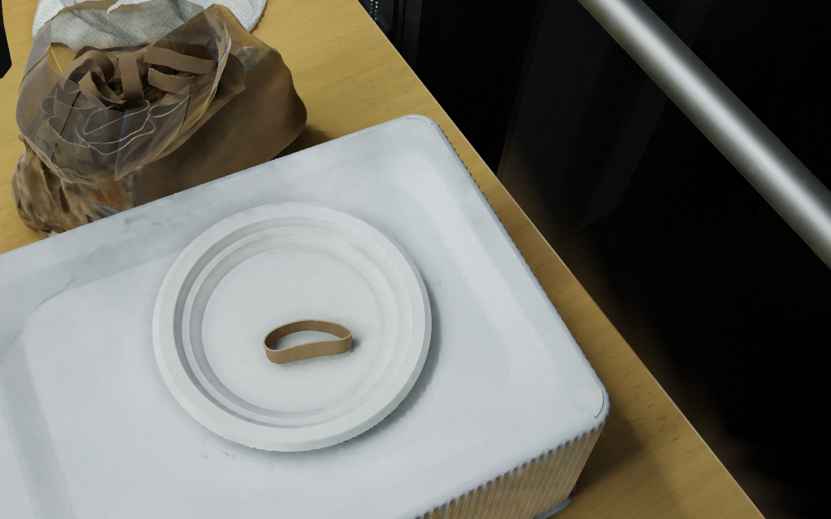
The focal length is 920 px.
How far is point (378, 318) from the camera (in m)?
0.595
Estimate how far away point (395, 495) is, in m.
0.534
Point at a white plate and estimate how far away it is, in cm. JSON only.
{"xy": [315, 247], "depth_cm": 61.8}
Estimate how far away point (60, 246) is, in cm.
60.4
